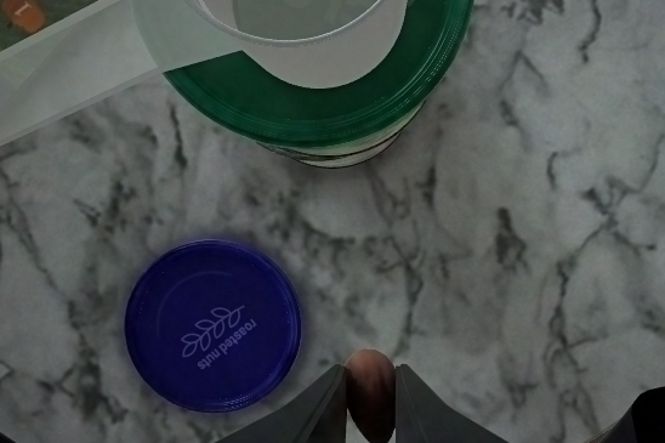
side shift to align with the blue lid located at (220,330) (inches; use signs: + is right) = -3.0
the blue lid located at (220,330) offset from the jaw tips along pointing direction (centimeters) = 10.3
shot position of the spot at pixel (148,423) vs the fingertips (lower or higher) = lower
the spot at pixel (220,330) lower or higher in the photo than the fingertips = higher
